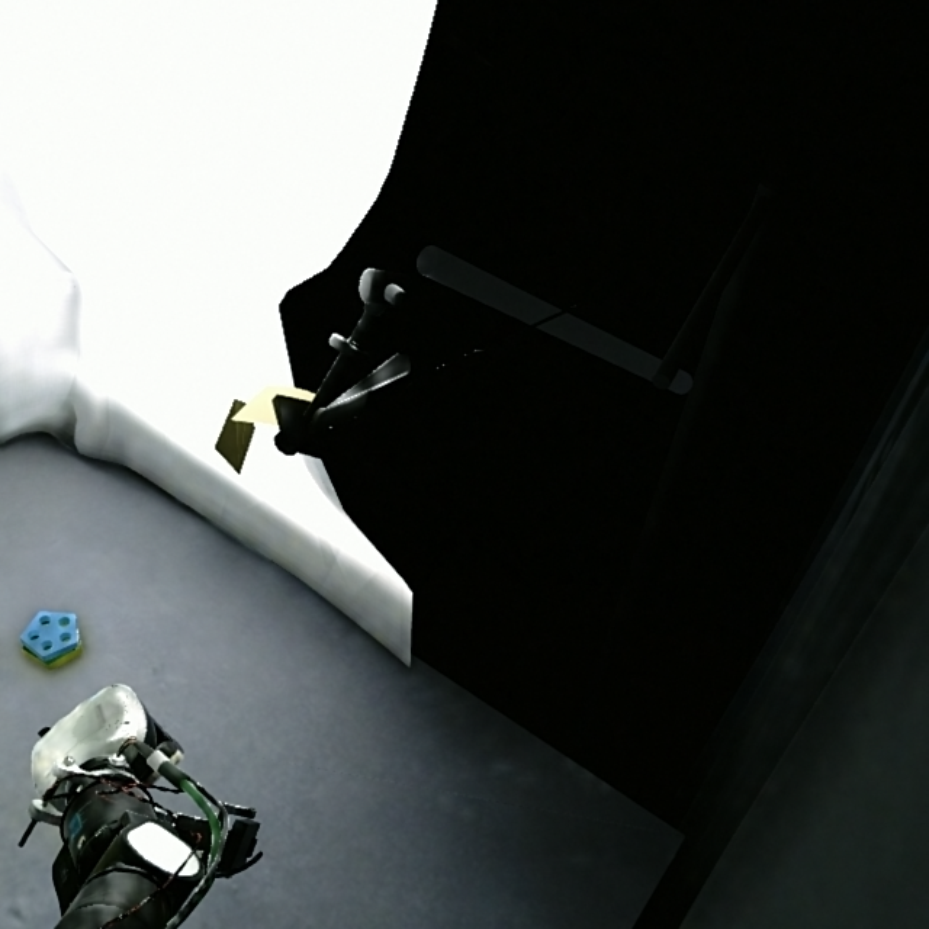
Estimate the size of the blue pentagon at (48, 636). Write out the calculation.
Real size ≈ 5.3 cm
Opposite edges: (20, 636), (78, 636)
Size in the image = 78 - 20 = 58 px
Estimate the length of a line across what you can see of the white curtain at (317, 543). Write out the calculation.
Real size ≈ 23.4 cm
Opposite edges: (251, 466), (410, 649)
Size in the image = √((410 - 251)² + (649 - 466)²) = 242 px
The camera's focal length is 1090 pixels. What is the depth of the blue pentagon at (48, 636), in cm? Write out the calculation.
Distance = focal length × real size / size in the image = 1090 × 5.3 / 58 = 99.6 cm
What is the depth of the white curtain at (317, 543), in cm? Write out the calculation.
Distance = focal length × real size / size in the image = 1090 × 23.4 / 242 = 105.4 cm
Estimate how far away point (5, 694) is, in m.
1.011
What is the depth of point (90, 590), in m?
1.099
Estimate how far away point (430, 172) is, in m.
1.245
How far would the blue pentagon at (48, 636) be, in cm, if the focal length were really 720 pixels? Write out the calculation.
Distance = focal length × real size / size in the image = 720 × 5.3 / 58 = 65.8 cm
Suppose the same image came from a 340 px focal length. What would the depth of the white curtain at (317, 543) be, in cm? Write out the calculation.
Distance = focal length × real size / size in the image = 340 × 23.4 / 242 = 32.9 cm
